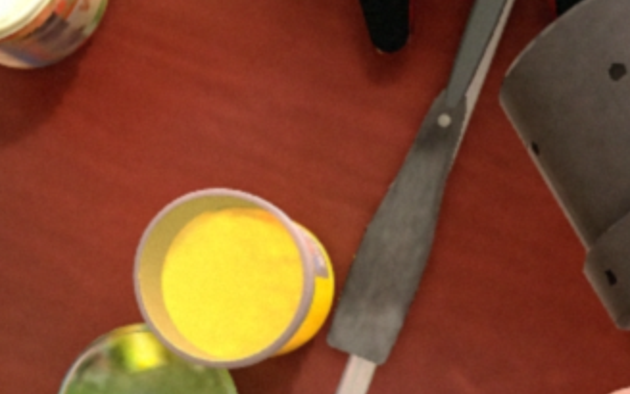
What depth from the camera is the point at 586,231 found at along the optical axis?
1.109ft

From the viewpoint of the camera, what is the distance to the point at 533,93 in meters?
0.339

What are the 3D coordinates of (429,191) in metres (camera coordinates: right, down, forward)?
(0.076, -0.004, 0.918)

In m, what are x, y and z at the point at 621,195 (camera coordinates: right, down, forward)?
(0.071, 0.000, 0.323)

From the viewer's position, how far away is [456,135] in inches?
36.19

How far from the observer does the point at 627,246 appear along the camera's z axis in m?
0.320

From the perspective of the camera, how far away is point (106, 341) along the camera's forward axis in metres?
0.876

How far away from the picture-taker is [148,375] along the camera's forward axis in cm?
87.3

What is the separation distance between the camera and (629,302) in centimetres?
32.5

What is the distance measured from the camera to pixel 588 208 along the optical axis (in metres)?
0.333

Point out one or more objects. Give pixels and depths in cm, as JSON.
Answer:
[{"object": "dark grey spatula", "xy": [373, 318], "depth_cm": 91.5}]
